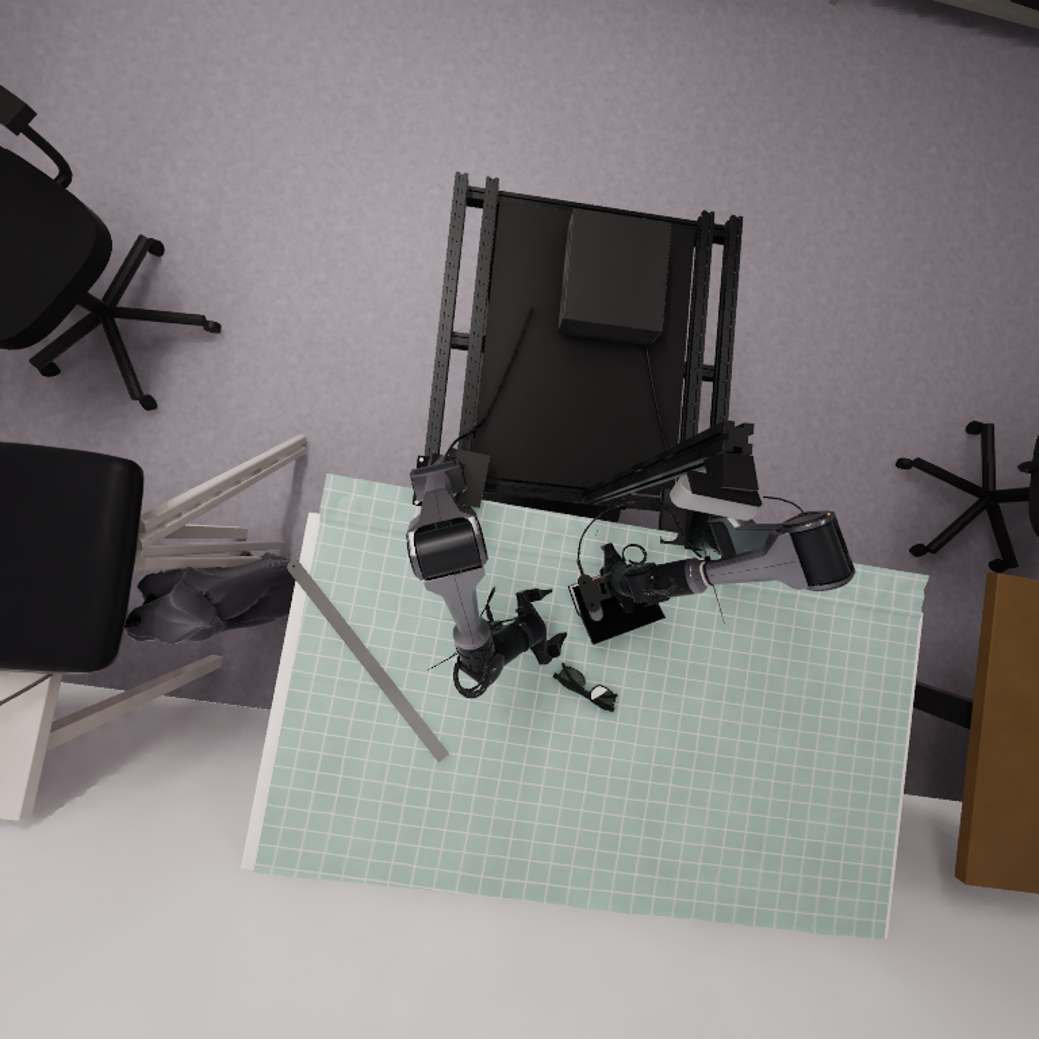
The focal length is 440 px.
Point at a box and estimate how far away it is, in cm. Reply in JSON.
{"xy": [618, 253], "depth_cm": 100.0}
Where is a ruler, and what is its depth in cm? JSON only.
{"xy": [330, 617], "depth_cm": 94.6}
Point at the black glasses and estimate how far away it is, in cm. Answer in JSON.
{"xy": [595, 694], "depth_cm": 96.1}
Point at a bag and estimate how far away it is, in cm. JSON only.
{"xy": [198, 601], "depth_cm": 103.3}
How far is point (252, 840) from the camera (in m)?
0.917
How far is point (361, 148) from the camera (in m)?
1.760
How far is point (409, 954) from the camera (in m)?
0.791
